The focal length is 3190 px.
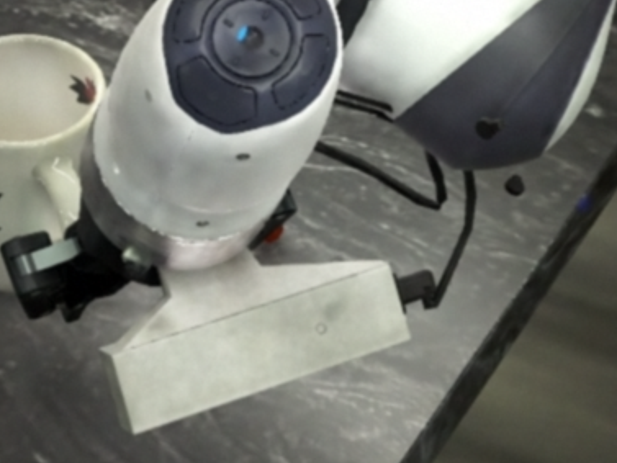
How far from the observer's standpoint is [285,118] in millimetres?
1243

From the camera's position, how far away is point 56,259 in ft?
4.793

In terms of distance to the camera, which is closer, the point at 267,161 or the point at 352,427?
the point at 267,161

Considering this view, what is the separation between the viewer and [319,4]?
1.249 meters

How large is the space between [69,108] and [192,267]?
33.1 cm

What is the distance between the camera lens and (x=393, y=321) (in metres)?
1.409

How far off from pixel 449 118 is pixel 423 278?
0.129m

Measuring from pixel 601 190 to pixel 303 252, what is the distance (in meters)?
0.180

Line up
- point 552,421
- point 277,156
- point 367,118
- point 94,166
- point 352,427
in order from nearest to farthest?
1. point 277,156
2. point 94,166
3. point 352,427
4. point 367,118
5. point 552,421

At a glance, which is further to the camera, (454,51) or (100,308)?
(100,308)

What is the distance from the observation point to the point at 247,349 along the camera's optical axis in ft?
4.555

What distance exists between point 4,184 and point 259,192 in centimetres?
35.6

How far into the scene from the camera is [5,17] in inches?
72.61

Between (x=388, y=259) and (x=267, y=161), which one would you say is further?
(x=388, y=259)

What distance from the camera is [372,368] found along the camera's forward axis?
5.401 ft

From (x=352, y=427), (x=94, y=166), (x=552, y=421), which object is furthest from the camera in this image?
(x=552, y=421)

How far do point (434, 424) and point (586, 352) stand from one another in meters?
1.384

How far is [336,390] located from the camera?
1635mm

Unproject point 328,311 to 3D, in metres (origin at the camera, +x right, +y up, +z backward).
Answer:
(0.009, -0.035, -1.399)

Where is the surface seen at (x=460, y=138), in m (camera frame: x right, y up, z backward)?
(0.063, 0.038, -1.315)

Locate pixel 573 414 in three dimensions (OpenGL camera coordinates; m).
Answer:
(0.244, -0.169, -2.943)

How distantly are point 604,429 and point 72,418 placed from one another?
1371 millimetres

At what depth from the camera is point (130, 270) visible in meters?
1.375
